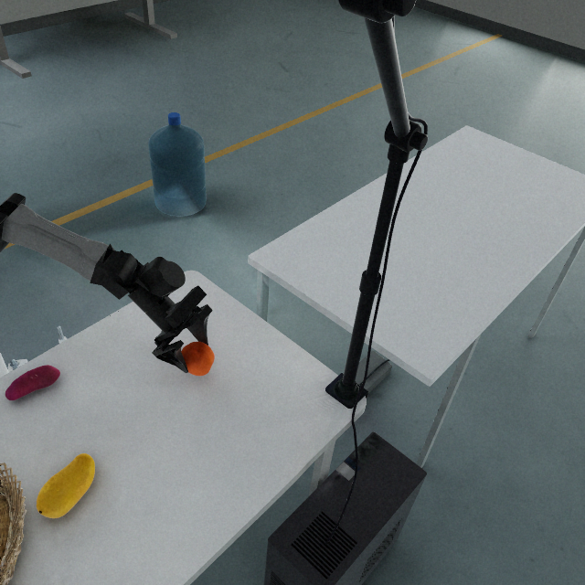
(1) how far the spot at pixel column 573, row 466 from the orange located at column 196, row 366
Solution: 1.52m.
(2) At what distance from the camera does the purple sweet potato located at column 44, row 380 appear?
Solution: 1.17m.
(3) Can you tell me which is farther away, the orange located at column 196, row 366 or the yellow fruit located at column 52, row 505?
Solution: The orange.
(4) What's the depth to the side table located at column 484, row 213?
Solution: 1.79m.
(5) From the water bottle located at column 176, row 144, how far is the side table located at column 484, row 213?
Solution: 1.53m.
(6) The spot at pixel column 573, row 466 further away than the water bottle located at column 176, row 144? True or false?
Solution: False.
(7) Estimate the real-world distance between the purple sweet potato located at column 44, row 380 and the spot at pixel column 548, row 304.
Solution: 1.94m.
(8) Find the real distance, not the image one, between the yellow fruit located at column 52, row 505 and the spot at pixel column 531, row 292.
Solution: 2.33m.
